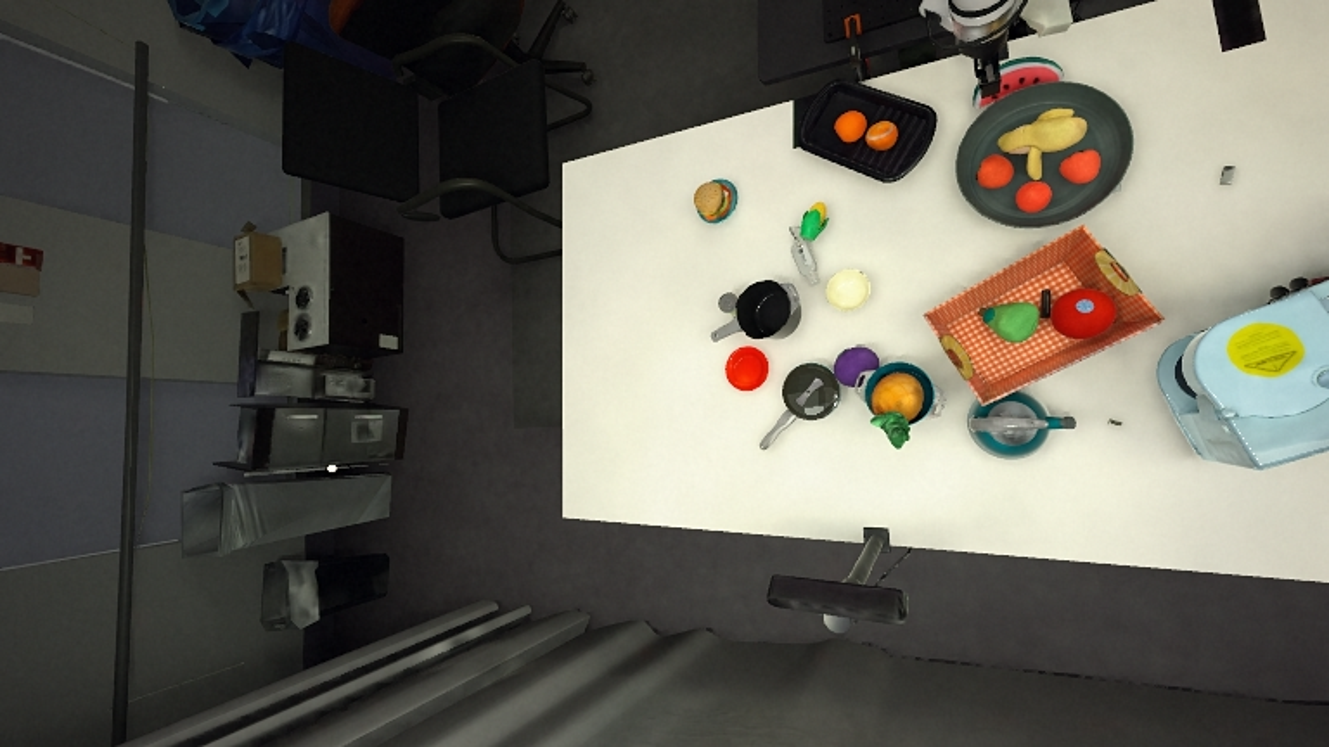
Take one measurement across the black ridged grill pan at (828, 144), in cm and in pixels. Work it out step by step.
True span ≈ 25.6 cm
Opposite edges: (808, 104), (925, 152)
Span in the image = √((925 − 808)² + (152 − 104)²) = 126 px
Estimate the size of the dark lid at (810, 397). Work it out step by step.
True span ≈ 11.2 cm
Opposite edges: (810, 363), (810, 420)
Span in the image = 420 − 363 = 57 px
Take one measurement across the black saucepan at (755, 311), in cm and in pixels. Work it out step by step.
True span ≈ 11.5 cm
Opposite edges: (755, 282), (756, 338)
Span in the image = √((756 − 755)² + (338 − 282)²) = 56 px
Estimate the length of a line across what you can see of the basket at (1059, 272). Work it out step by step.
True span ≈ 18.0 cm
Opposite edges: (1013, 263), (1070, 365)
Span in the image = √((1070 − 1013)² + (365 − 263)²) = 117 px
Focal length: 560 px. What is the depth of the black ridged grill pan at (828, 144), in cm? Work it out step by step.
Distance from the camera = focal length × true span / span in the image = 560 × 25.6 / 126 = 113.8 cm
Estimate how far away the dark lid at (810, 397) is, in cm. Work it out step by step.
Distance from the camera = focal length × true span / span in the image = 560 × 11.2 / 57 = 110.0 cm
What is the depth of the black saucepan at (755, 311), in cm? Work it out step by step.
Distance from the camera = focal length × true span / span in the image = 560 × 11.5 / 56 = 115.0 cm
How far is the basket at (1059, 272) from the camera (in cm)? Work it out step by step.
Distance from the camera = focal length × true span / span in the image = 560 × 18.0 / 117 = 86.2 cm
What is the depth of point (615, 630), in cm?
198.9
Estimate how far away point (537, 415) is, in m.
2.429
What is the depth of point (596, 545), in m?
2.243
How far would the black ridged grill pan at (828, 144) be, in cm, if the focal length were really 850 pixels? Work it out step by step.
Distance from the camera = focal length × true span / span in the image = 850 × 25.6 / 126 = 172.7 cm
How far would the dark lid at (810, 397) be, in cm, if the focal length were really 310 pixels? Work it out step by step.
Distance from the camera = focal length × true span / span in the image = 310 × 11.2 / 57 = 60.9 cm
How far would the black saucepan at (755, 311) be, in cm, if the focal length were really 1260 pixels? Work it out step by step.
Distance from the camera = focal length × true span / span in the image = 1260 × 11.5 / 56 = 258.8 cm
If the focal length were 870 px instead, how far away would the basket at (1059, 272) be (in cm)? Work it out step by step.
Distance from the camera = focal length × true span / span in the image = 870 × 18.0 / 117 = 133.8 cm
